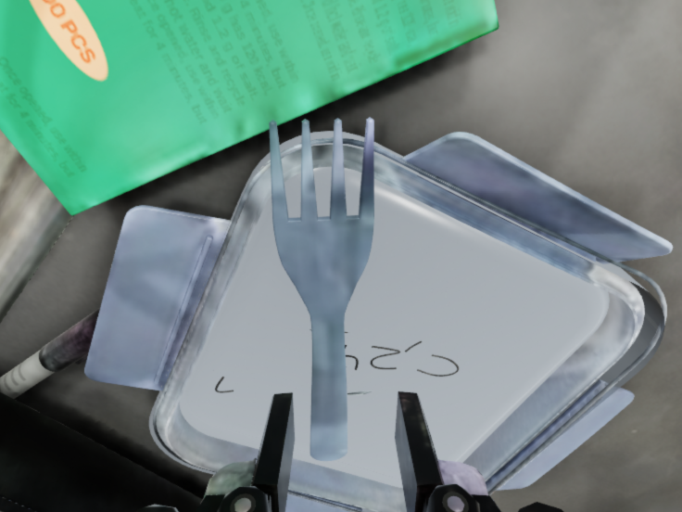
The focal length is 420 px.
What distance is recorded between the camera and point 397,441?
142 mm

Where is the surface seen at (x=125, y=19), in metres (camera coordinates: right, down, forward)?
(-0.050, -0.055, 0.096)

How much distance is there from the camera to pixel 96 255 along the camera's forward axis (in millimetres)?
153

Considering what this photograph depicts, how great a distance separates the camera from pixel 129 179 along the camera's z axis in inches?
4.55

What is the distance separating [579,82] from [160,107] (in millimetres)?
122

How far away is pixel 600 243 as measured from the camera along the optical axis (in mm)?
132

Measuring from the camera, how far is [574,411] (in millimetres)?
180

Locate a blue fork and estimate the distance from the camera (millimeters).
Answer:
(335, 238), 130 millimeters

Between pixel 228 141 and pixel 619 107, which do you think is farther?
pixel 619 107

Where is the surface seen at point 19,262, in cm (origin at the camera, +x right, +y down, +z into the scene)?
(-11.6, 0.2, 14.9)

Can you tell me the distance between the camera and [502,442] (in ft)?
0.657

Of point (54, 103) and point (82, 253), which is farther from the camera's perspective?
point (82, 253)

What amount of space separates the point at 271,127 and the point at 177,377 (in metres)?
0.110

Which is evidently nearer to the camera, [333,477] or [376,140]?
[376,140]

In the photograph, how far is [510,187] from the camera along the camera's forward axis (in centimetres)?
11.8

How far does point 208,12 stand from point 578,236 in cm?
12.3

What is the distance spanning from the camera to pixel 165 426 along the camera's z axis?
0.569 ft

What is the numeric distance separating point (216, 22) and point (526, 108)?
0.311ft

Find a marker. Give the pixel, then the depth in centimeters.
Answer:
(10, 381), 17.0 centimeters
